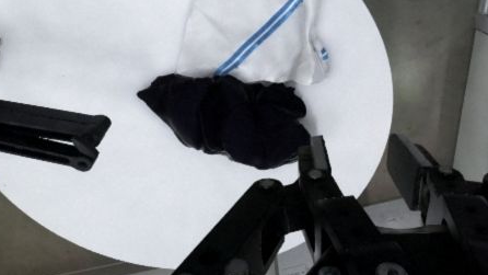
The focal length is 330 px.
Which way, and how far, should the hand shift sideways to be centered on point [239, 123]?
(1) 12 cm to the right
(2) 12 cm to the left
(2)
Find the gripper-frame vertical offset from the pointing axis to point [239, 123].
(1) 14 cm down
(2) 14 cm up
(1)
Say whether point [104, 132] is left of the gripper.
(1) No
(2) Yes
(2)
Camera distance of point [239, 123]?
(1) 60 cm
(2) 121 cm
(1)
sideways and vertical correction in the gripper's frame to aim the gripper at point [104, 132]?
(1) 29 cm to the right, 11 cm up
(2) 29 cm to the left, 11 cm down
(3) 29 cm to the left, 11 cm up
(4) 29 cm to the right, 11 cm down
(2)
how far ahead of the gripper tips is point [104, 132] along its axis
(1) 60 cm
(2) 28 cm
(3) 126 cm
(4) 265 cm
(2)
